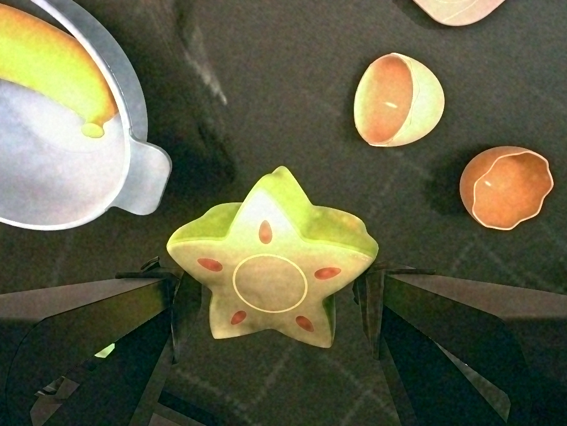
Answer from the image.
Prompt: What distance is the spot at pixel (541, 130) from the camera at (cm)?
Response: Approx. 22.1 cm.

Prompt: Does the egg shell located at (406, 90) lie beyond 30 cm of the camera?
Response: No.

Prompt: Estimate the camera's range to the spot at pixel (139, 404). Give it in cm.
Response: Approx. 8.7 cm.

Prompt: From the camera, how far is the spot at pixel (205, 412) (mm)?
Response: Approx. 372 mm.

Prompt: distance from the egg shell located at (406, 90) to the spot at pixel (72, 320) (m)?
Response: Approx. 0.198 m.

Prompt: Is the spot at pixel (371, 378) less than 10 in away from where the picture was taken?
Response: No.

